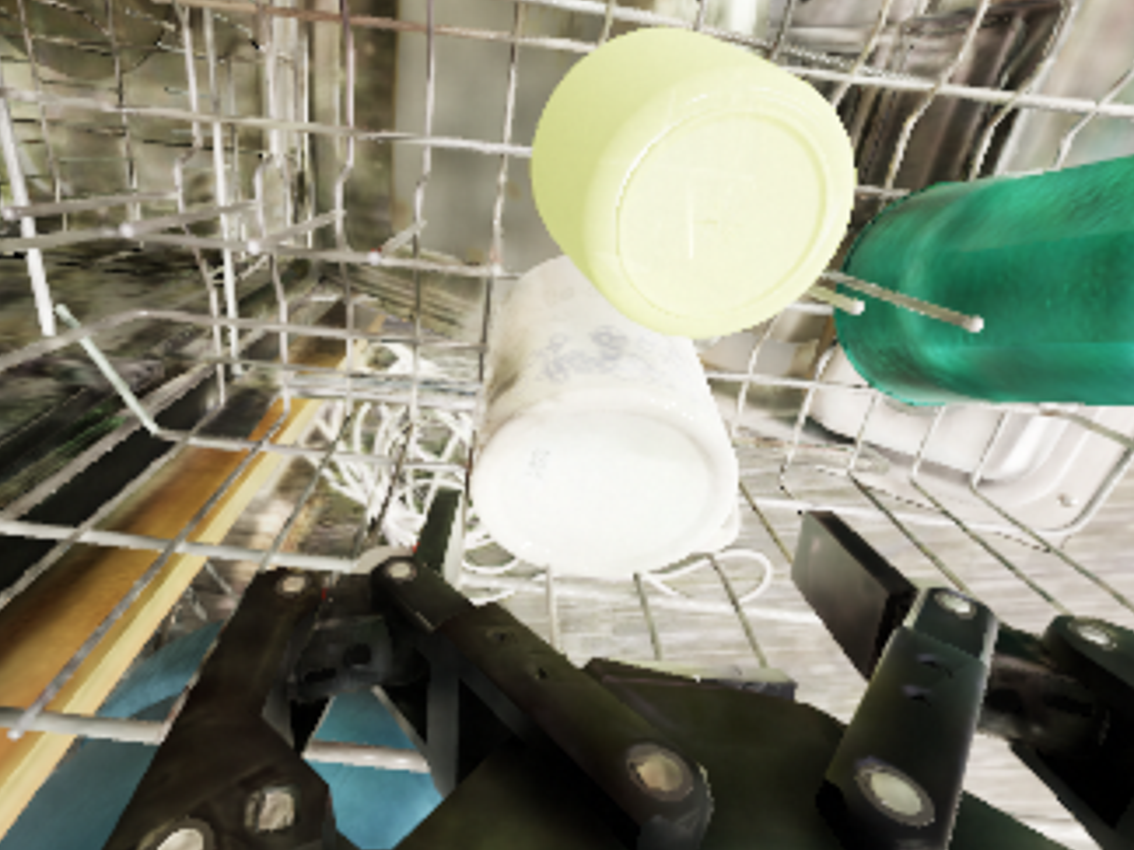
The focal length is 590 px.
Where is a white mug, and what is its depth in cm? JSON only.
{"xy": [603, 442], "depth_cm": 17.2}
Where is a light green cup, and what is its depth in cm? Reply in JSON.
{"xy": [673, 173], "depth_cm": 12.2}
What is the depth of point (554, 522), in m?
0.20
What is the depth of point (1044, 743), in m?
0.10
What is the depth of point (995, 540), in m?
1.01
